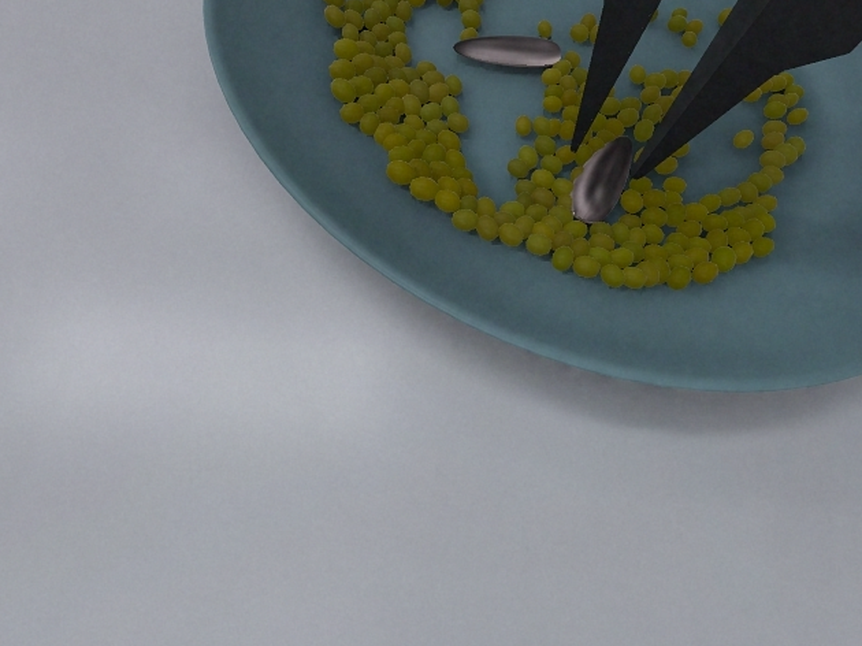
For a two-finger grasp, how wide is the sunflower seed seen at (599, 173)? A rough figure will do. -> 1 cm
